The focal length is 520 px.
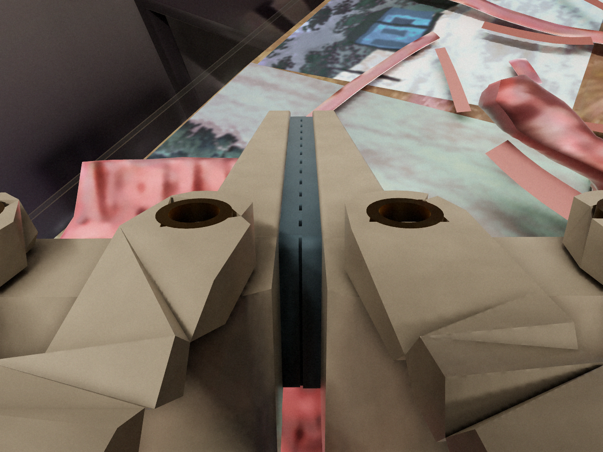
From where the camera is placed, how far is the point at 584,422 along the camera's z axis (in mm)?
21

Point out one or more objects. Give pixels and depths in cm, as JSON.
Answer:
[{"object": "pink strip", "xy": [492, 10], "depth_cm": 24.3}]

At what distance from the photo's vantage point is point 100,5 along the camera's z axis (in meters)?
1.029

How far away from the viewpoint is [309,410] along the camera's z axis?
0.135 meters

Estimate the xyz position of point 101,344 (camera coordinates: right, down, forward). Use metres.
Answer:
(-0.011, 0.006, 0.028)

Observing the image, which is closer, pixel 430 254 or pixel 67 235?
pixel 430 254

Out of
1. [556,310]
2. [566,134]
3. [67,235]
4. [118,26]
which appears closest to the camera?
[556,310]

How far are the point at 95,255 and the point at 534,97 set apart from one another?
0.376 feet

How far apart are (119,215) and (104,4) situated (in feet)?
3.379

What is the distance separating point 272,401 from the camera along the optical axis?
4.4cm

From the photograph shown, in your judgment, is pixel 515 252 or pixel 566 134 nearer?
pixel 515 252

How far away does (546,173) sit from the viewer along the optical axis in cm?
13.3

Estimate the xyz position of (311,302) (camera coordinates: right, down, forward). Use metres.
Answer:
(0.001, 0.008, 0.053)

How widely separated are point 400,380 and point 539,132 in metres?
0.102

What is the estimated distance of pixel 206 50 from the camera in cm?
129.3

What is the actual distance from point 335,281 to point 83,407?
0.021 m

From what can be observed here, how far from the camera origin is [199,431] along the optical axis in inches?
1.74

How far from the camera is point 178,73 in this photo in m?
1.079
